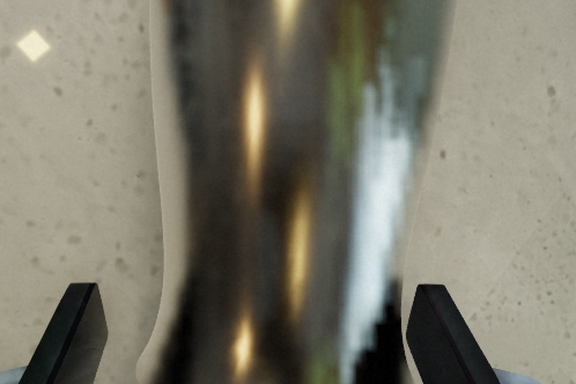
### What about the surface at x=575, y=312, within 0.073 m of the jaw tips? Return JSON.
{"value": false}

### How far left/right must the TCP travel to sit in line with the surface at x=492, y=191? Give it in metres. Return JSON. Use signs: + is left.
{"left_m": -0.098}

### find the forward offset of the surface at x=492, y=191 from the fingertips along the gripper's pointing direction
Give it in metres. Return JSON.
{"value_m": 0.055}

